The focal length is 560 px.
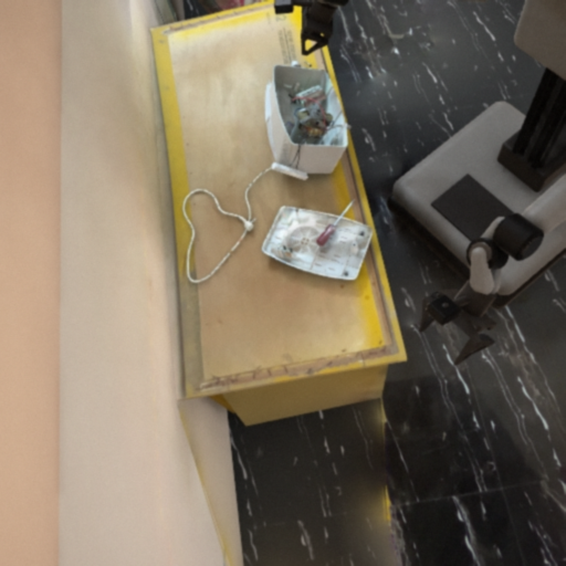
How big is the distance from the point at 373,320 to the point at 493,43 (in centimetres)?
139.4

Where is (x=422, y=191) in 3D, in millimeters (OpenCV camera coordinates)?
(414, -270, 1663)

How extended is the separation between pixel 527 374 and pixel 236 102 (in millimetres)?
1117

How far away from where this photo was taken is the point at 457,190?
64.60 inches

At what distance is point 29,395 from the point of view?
653 mm

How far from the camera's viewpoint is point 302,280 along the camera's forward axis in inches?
49.98

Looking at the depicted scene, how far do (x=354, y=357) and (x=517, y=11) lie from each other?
64.65 inches

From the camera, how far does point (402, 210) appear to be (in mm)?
1748

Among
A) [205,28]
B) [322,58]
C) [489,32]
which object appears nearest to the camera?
[322,58]

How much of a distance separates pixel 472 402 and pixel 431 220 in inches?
21.16

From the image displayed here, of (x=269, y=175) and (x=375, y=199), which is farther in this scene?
(x=375, y=199)

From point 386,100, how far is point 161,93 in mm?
875

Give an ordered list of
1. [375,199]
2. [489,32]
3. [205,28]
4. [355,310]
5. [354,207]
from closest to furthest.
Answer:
1. [355,310]
2. [354,207]
3. [205,28]
4. [375,199]
5. [489,32]

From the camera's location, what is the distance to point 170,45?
1583 mm

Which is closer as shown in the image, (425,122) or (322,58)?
(322,58)

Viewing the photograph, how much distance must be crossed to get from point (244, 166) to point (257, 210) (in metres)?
0.132

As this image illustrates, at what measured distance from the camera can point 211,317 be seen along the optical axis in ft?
4.155

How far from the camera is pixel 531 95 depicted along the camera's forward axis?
1.951 metres

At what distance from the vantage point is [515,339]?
65.16 inches

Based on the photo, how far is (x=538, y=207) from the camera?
93.7 cm

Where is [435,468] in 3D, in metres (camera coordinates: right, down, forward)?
(0.422, 0.514, 1.558)

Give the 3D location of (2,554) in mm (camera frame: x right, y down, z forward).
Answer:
(-276, 267, 554)

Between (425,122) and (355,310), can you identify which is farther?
(425,122)
